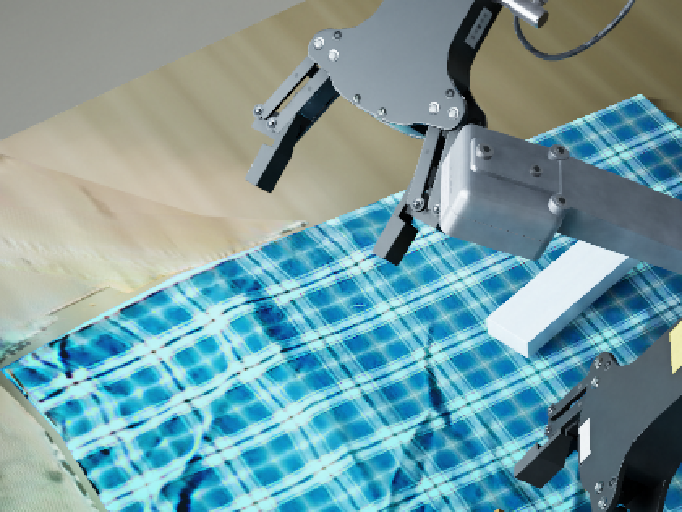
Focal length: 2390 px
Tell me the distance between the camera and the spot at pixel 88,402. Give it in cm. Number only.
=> 121
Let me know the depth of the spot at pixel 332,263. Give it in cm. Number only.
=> 126
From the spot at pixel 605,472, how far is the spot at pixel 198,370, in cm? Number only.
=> 27
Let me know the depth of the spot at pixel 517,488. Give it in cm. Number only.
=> 114
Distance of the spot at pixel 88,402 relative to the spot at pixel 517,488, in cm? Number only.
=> 22
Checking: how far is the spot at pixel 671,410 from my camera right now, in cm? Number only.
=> 99
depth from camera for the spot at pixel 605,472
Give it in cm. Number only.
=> 102
